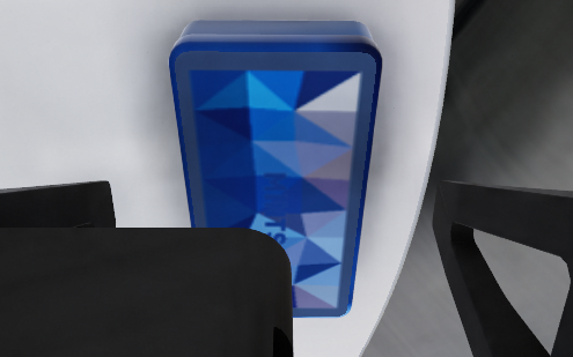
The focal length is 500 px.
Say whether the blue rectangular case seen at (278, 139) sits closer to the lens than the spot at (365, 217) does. yes
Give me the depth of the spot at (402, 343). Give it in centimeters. approx. 56.3 centimeters
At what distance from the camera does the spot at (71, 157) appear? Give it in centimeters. approx. 14.8 centimeters
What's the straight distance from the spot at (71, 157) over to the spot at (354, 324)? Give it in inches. approx. 4.7 inches
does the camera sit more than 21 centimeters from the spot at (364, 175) no
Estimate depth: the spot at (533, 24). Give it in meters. approx. 0.496 meters
